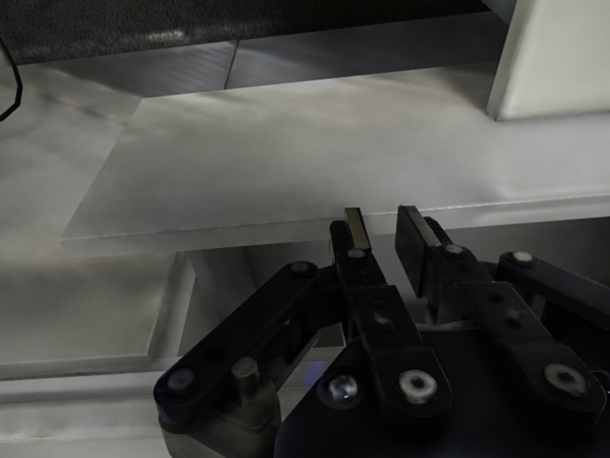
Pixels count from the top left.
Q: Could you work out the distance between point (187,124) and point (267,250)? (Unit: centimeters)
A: 17.1cm
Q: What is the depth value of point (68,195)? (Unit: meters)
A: 0.495m
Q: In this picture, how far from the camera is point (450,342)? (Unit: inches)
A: 3.4in
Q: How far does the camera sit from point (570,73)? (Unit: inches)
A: 9.5in
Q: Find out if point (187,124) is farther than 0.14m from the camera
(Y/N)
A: Y
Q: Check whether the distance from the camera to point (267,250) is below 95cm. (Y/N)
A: Y
